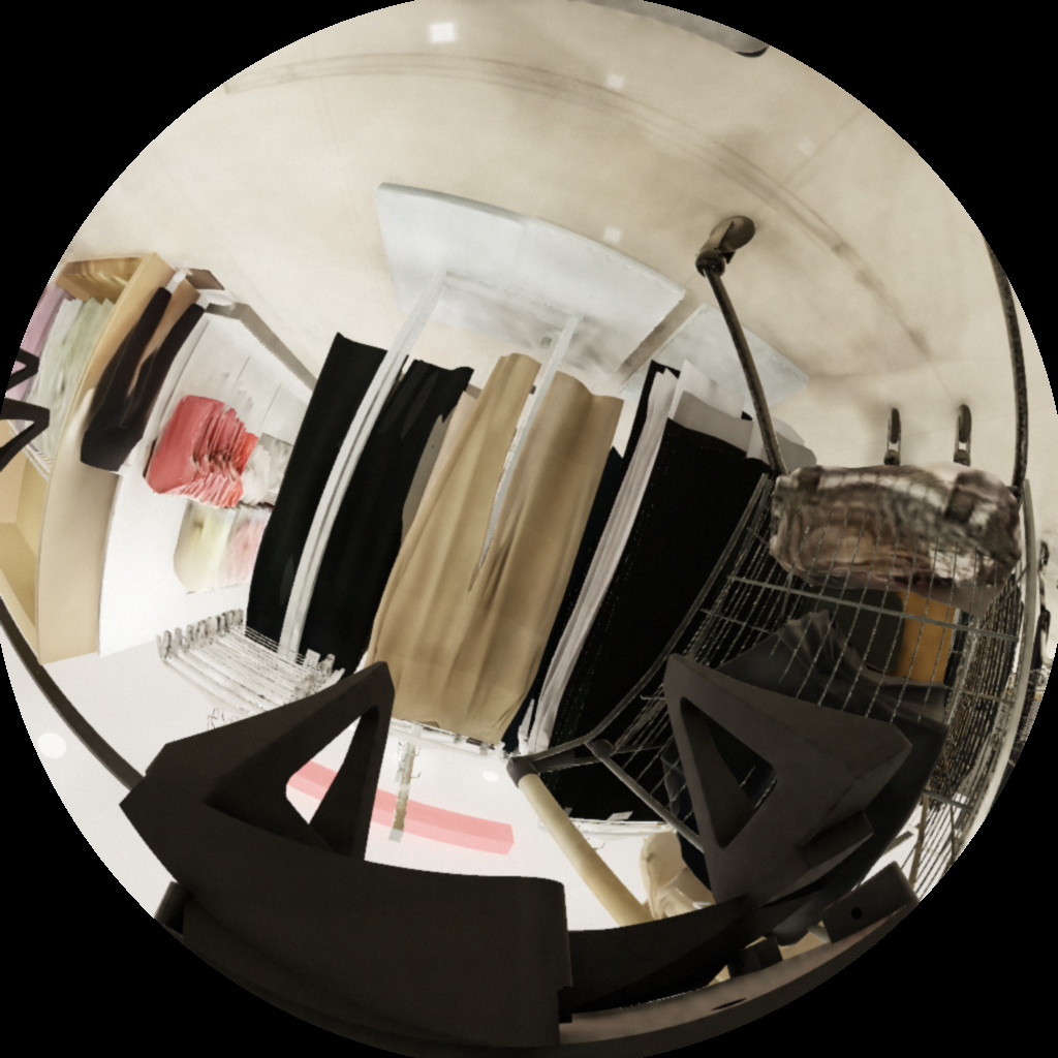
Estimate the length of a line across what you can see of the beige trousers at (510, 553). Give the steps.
Real size ≈ 33.6 cm
Endpoints: (414, 519), (570, 574)
Size in the image = sqrt((570 - 414)^2 + (574 - 519)^2) = 165 px
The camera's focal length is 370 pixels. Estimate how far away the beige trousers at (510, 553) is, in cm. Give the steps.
Depth = focal length * real size / size in the image = 370 * 33.6 / 165 = 75.3 cm
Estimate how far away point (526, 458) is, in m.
0.747
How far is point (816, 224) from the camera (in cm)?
35.4
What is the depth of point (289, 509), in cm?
86.4
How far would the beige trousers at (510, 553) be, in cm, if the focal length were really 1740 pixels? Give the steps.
Depth = focal length * real size / size in the image = 1740 * 33.6 / 165 = 354.3 cm
